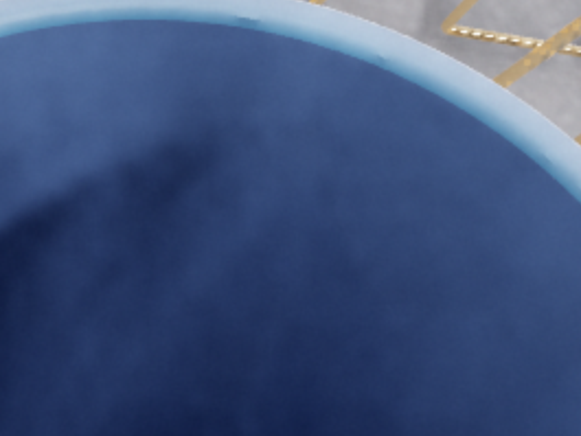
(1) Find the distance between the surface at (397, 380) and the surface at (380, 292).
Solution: about 1.4 centimeters
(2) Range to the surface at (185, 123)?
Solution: about 10.7 centimeters
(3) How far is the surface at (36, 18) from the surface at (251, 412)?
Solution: about 7.8 centimeters
